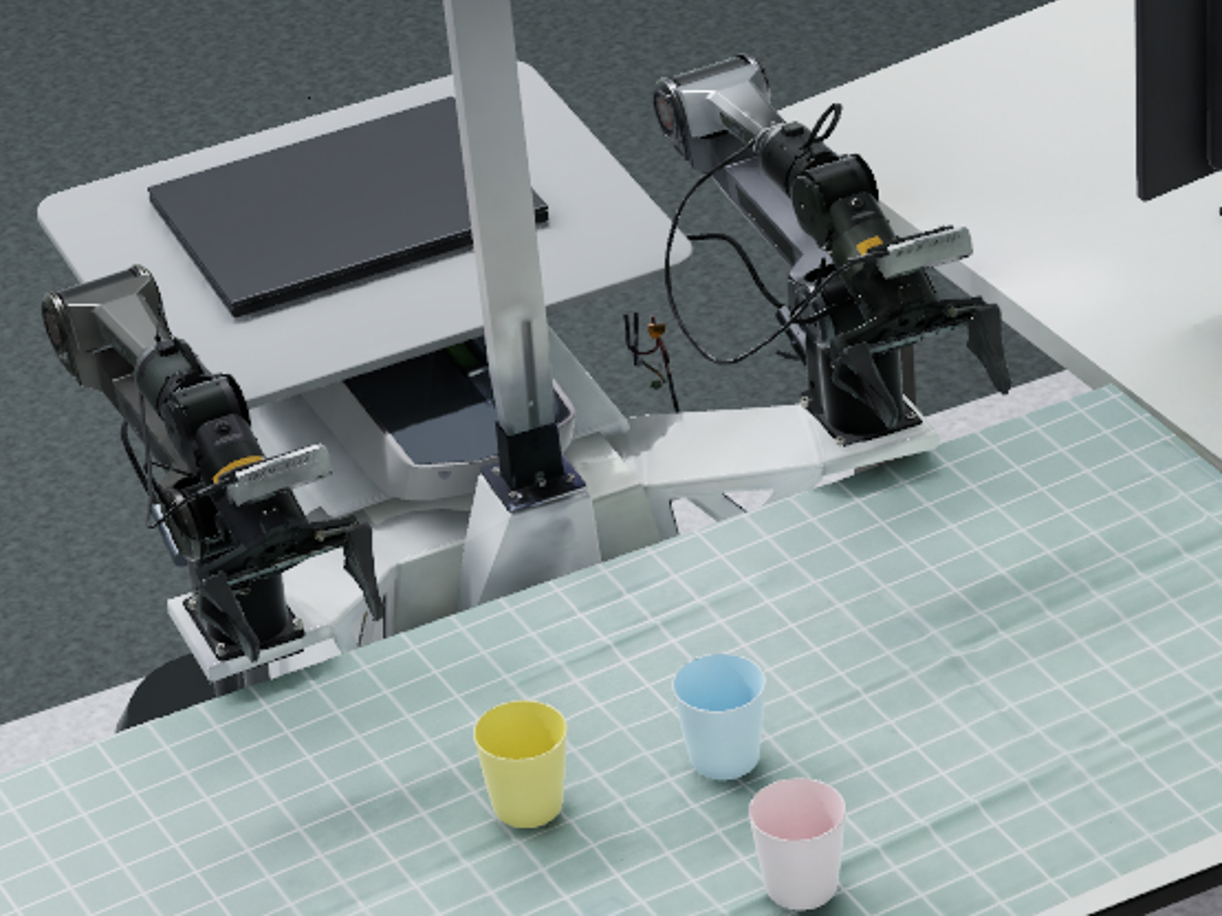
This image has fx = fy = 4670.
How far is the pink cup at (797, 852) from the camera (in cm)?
364.4
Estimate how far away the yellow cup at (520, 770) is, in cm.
375.1
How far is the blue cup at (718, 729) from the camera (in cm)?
380.4
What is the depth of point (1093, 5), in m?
4.791
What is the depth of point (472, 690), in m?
3.942
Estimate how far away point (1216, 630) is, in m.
3.928
